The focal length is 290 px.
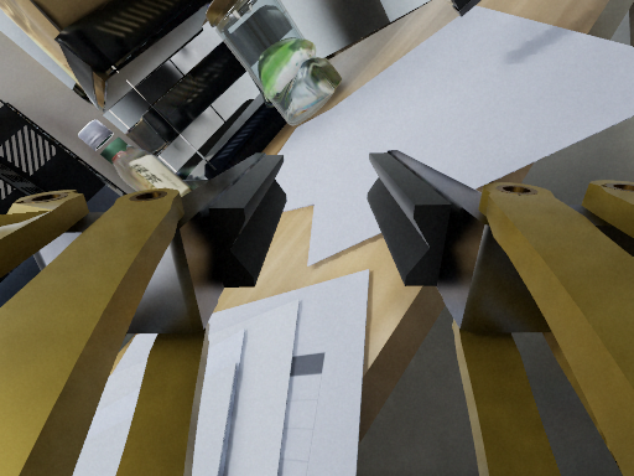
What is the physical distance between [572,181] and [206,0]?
1105mm

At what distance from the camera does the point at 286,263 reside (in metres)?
0.233

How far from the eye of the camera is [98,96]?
0.516m

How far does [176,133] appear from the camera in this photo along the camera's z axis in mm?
447

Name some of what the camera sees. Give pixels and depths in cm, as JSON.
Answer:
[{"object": "white paper form", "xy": [315, 417], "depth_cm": 13.1}, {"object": "snack bag", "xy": [325, 76], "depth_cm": 45.0}, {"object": "clear jar", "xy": [251, 27], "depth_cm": 39.4}, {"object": "white paper sheets", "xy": [263, 339], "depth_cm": 18.4}]

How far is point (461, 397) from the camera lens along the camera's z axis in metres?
0.740

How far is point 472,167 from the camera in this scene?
6.60 inches

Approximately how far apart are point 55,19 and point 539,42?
52.5cm

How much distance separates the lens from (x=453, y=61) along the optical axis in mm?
272

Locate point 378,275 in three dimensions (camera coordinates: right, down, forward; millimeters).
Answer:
(35, 21, 165)

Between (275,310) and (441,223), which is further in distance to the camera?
(275,310)

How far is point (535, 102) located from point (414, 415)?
0.832 m

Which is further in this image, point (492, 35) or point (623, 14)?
point (492, 35)

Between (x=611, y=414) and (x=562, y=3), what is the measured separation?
13.20 inches

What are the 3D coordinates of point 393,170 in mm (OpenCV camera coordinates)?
(23, -21, 90)

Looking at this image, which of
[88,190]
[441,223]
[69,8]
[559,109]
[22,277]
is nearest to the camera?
[441,223]

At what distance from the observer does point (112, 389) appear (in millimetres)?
271

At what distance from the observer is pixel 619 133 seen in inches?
36.60
